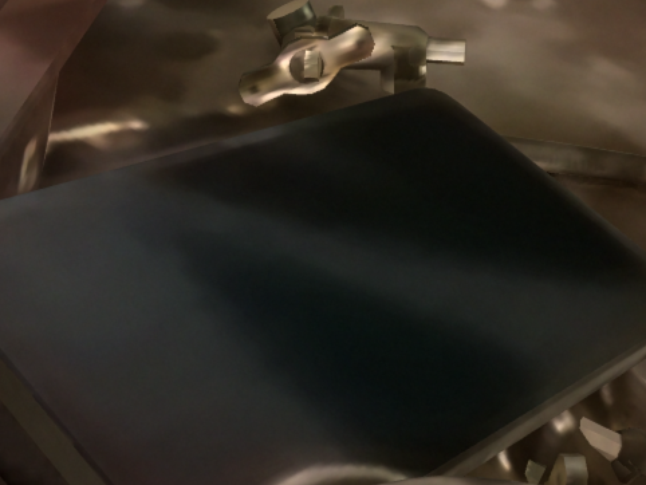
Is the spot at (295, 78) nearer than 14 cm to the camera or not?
No.
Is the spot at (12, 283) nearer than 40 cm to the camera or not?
Yes.
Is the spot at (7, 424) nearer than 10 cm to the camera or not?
No.
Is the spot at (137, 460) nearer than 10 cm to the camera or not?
No.
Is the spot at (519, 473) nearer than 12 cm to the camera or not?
No.
